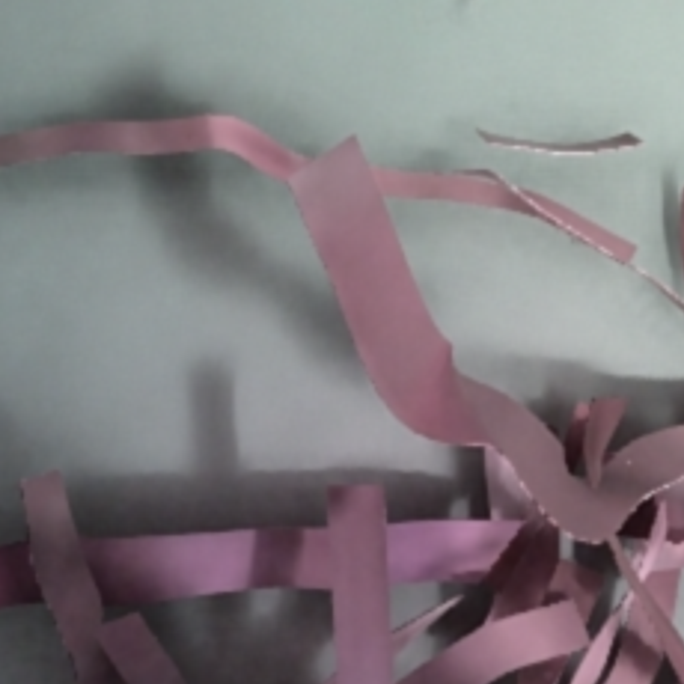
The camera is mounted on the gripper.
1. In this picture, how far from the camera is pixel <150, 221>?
Around 200 mm
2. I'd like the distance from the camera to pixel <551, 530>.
Around 187 mm
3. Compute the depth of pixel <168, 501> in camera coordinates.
Around 199 mm
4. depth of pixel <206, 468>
Around 198 mm
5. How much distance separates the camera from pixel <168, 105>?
Around 200 mm
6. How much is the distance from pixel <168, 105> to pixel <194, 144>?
Around 16 mm
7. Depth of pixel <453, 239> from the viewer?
Around 196 mm
